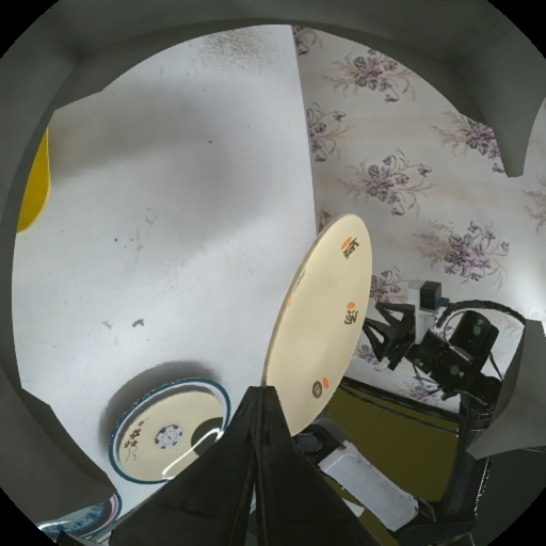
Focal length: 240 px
What is the distance between the camera and the beige plate at (320, 306)? 156 mm
Please determine whether the point at (66, 424) is closer to the camera than the light yellow plate at (196, 414). True or false? true
Work out how far the point at (355, 300) is from the camera's viewpoint. 201 mm
Tell me the distance from the camera to the point at (234, 364). 315 mm
The light yellow plate at (196, 414) to the point at (337, 510), how far? 284 mm
i need the depth for the point at (337, 510) 31 mm
Does the point at (155, 391) fall at a range of less than 90 mm from the camera? True or false? false
Find the depth of the point at (260, 117). 254 mm
